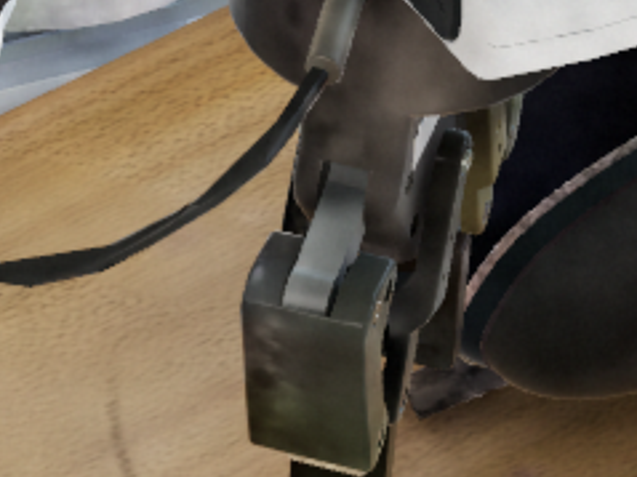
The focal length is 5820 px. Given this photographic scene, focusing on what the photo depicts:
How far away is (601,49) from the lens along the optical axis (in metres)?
1.105

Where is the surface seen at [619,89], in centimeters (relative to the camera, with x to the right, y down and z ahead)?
(7.5, -3.7, 145.0)

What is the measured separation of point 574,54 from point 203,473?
0.297 metres

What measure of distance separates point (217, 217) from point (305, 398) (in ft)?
0.846

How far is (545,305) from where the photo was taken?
1.354m

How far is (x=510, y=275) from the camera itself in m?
1.358

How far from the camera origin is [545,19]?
3.589ft

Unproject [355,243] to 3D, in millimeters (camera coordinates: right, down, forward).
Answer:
(8, 1, 1190)

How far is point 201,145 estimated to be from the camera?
1.476 meters

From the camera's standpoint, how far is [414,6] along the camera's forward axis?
1115mm

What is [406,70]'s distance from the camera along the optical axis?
116.9 cm

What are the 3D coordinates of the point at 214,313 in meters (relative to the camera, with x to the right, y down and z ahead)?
(-0.025, 0.018, 1.423)

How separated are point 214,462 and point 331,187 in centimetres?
20.0

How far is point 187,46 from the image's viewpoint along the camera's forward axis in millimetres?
1509

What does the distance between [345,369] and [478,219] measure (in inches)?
3.95

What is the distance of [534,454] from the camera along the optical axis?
138.2cm
